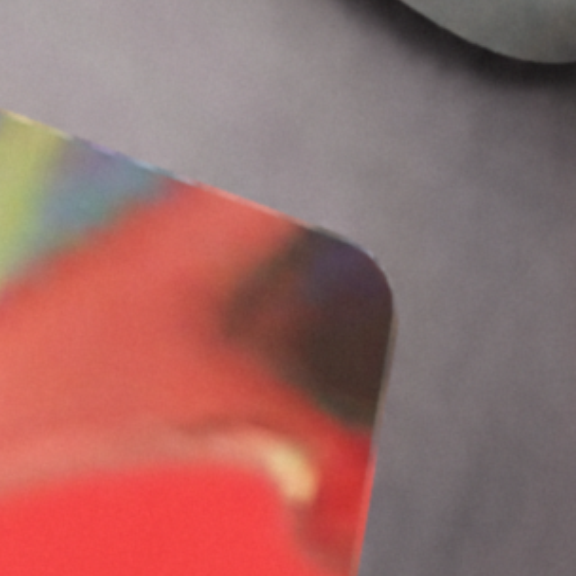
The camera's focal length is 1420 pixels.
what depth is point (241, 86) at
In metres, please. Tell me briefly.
Around 1.313 meters.

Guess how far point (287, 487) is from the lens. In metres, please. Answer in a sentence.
The depth is 0.714 meters.

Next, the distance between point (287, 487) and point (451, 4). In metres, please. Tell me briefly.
~0.709 meters

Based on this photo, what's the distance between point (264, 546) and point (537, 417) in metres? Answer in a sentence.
That's roughly 0.666 meters.

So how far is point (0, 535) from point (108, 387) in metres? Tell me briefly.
approx 0.088 meters

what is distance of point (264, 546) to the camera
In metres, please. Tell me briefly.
Close to 0.700 meters.

